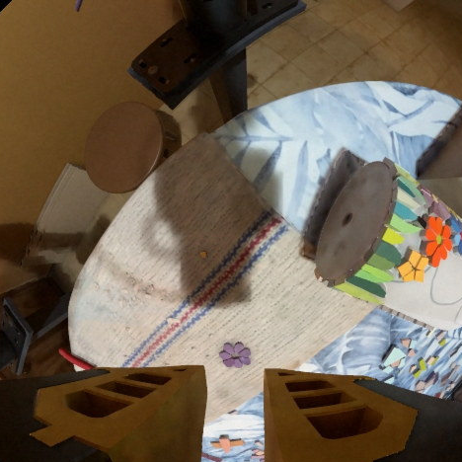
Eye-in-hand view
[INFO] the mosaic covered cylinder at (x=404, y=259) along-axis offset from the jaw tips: 4.9 cm.
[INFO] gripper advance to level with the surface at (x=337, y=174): 14.4 cm.
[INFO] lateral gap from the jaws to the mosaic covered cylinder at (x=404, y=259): Right: 9.9 cm.
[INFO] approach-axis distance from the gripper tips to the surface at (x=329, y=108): 13.4 cm.
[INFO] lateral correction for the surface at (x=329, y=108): Right.
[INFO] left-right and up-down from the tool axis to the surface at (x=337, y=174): Right: 9.2 cm / up: 11.6 cm.
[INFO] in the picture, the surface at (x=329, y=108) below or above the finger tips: Above.
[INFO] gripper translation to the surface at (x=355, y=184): Right: 9.4 cm / up: 9.8 cm / forward: 10.8 cm.
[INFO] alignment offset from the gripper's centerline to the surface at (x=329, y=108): Right: 8.7 cm / up: 18.7 cm.
